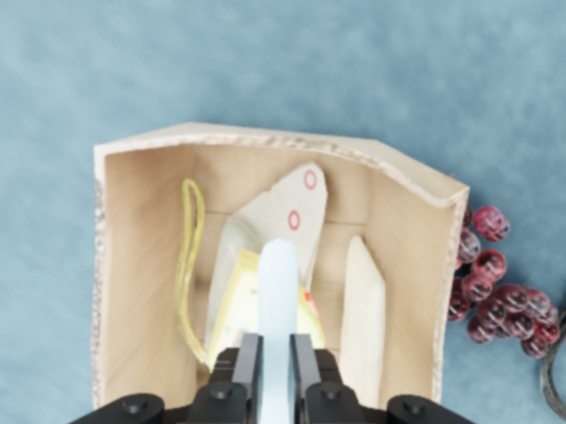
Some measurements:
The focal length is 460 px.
Q1. please estimate depth for the yellow tape measure at (241, 288)
A1. Looks like 27cm.

Q2. please estimate depth for the grapes at (523, 313)
A2. Looks like 32cm.

Q3. please estimate depth for the point at (98, 226)
A3. Looks like 17cm.

Q4. please estimate depth for the point at (349, 121)
A4. Looks like 32cm.

Q5. please estimate depth for the beige slab at (368, 371)
A5. Looks like 26cm.

Q6. please estimate depth for the point at (406, 80)
A6. Looks like 31cm.

